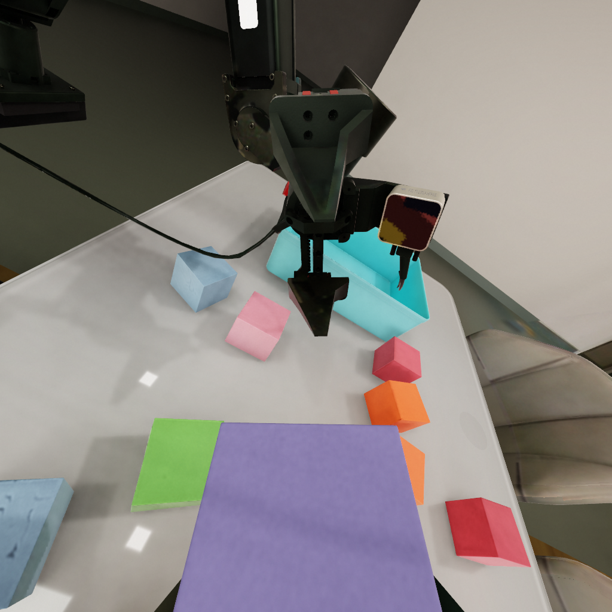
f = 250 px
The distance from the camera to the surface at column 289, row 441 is 8 centimetres.
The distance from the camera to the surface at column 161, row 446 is 21 centimetres.
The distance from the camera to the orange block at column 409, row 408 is 37 centimetres.
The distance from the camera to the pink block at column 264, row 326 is 33 centimetres.
